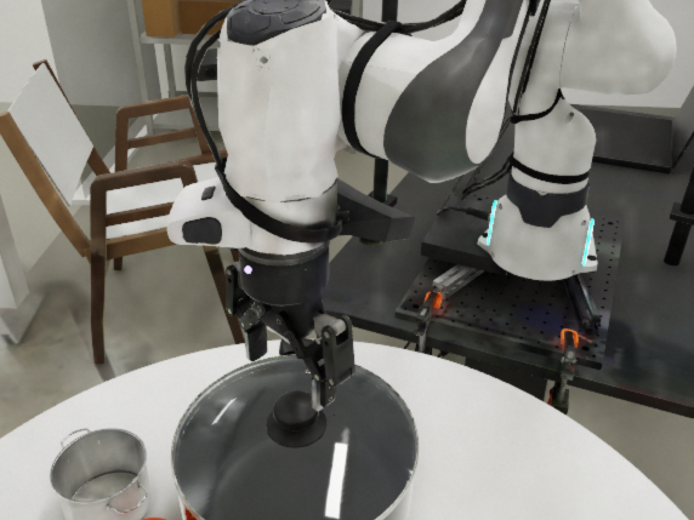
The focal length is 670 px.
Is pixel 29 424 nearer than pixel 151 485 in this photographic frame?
No

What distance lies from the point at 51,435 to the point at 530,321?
669 millimetres

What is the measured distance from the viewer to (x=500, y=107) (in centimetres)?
48.4

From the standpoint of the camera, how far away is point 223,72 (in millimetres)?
450

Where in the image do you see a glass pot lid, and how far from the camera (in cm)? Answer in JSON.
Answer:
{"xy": [320, 498], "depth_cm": 61.5}

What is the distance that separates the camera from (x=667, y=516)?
745 mm

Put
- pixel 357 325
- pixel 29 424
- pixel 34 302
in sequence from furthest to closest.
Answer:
pixel 34 302
pixel 357 325
pixel 29 424

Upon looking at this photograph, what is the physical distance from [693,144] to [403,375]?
1155 mm

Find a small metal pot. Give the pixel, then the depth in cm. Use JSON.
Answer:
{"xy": [108, 503], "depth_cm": 68.9}

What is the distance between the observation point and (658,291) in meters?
1.096

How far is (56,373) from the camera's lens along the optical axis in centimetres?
199.8

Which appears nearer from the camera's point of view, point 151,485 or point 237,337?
point 151,485

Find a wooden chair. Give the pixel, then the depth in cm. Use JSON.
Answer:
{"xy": [39, 130], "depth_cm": 178.1}

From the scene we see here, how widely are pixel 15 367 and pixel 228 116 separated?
1.843m

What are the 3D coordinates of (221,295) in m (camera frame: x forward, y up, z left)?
(1.959, -0.101, 0.364)

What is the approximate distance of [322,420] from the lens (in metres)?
0.676

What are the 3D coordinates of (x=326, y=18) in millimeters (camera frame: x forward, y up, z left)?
(443, 161, 13)

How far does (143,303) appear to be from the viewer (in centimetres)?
228.0

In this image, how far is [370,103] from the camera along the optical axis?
48.3 centimetres

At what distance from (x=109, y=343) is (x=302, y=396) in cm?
160.6
